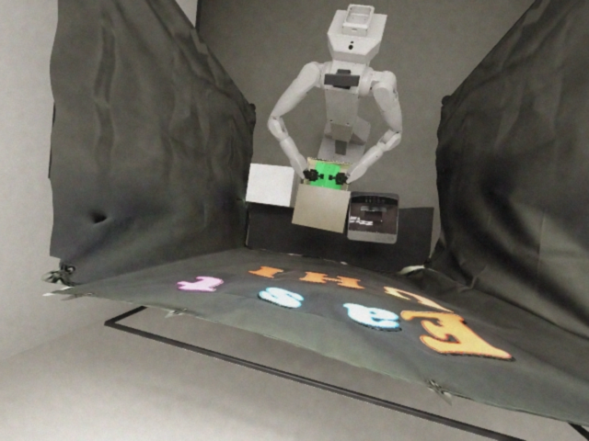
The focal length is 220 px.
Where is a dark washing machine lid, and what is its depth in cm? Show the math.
Location: (374, 213)
Opposite edges: (349, 216), (396, 219)
Size in pixels = sqrt((396 - 349)^2 + (219 - 216)^2) = 47 px
Physical size: about 41.1 cm
Depth = focal length * physical size / size in pixels = 220 * 41.1 / 47 = 192.4 cm
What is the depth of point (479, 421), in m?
1.36
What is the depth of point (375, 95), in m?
1.27
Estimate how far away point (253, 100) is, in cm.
298.1
